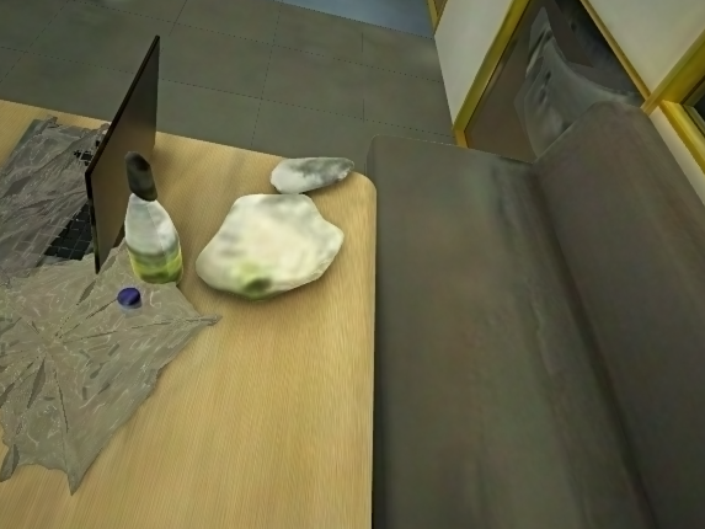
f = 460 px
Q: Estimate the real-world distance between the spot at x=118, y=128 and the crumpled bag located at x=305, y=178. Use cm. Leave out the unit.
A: 33.9
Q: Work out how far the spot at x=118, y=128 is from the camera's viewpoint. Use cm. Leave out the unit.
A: 56.0
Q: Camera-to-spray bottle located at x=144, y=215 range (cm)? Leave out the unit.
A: 57.6
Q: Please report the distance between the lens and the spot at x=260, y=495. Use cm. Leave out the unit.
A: 55.4
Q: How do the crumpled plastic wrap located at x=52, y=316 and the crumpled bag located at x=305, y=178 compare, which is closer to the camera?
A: crumpled plastic wrap
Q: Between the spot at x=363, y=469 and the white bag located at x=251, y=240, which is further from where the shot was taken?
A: white bag located at x=251, y=240
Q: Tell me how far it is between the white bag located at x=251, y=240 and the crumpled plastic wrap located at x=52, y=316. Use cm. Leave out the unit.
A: 26.9
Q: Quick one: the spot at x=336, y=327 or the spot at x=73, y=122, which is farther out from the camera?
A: spot at x=73, y=122
